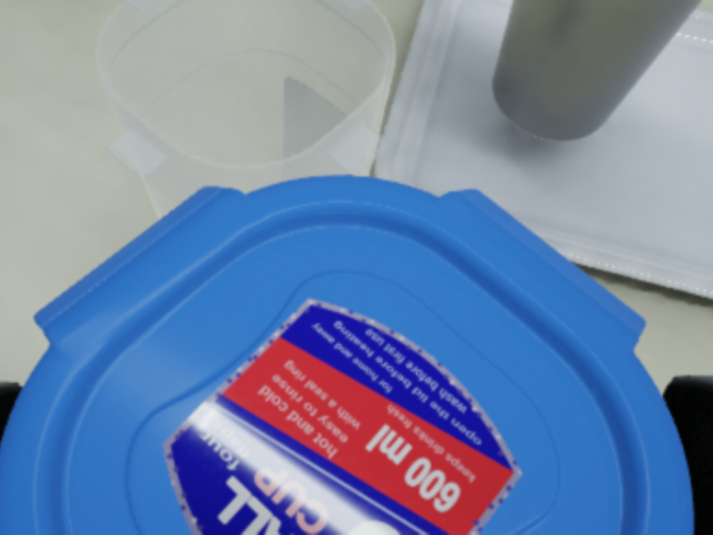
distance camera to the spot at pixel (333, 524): 85 mm.
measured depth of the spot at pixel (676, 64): 425 mm.
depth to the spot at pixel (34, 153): 367 mm.
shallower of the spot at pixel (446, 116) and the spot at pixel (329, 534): The spot at pixel (329, 534).
